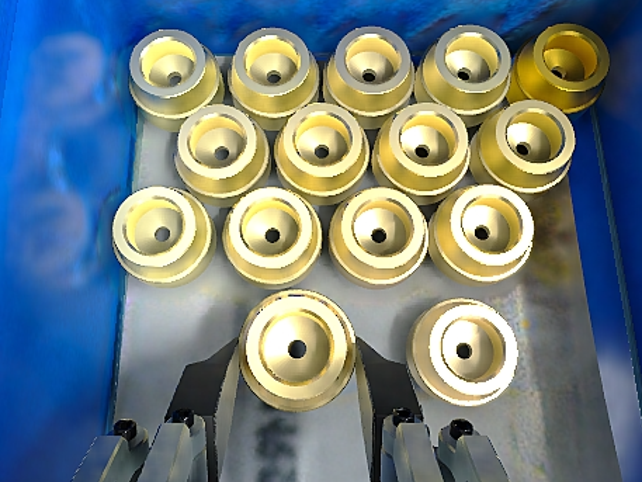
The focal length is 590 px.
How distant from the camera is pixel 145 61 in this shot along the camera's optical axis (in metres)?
0.246

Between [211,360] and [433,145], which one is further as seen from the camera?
[433,145]

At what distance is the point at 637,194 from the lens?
0.793 ft

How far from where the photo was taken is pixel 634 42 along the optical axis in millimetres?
240

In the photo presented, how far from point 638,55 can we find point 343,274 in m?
0.148

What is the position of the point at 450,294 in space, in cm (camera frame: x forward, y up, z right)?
(24.9, -2.2, 5.4)

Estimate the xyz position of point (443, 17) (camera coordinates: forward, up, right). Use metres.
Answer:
(0.252, 0.097, 0.053)

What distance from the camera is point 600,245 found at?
0.258m

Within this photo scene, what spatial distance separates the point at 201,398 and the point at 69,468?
0.077 meters

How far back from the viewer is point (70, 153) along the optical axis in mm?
200

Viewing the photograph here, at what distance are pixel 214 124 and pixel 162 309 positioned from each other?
0.080 meters

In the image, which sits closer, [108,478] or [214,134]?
[108,478]

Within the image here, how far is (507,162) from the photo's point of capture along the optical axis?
9.26 inches

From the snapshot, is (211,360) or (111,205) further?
(111,205)

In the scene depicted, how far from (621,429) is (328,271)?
0.131 meters

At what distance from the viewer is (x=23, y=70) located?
0.167 meters

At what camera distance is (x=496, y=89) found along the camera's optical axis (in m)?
0.244
